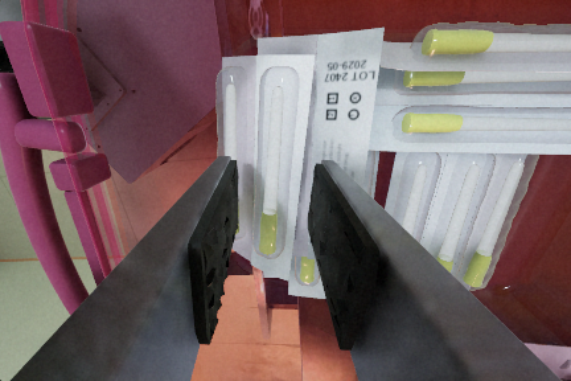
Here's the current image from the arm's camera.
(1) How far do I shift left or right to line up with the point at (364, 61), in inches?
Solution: right by 1.0
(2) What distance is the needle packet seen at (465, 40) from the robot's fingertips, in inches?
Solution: 2.8
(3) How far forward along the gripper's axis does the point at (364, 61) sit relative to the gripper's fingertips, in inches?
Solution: 0.3
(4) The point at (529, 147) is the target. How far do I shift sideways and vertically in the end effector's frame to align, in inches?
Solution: right by 3.5 / up by 0.5
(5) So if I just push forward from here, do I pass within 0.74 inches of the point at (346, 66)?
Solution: nope
